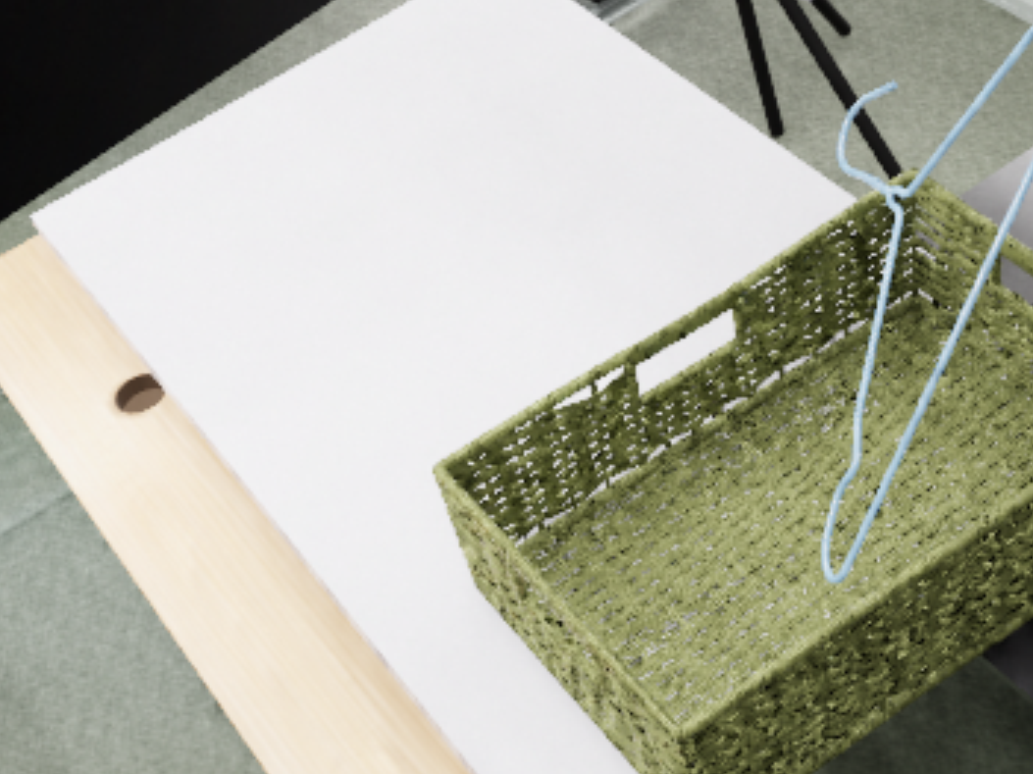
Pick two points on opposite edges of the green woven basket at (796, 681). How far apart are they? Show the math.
Real span: about 27.9 cm
Edges: (715, 295), (970, 658)
Span in pixels = sqrt((970 - 715)^2 + (658 - 295)^2) = 444 px
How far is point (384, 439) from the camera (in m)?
1.262
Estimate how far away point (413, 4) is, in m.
1.596
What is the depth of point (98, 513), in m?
1.306
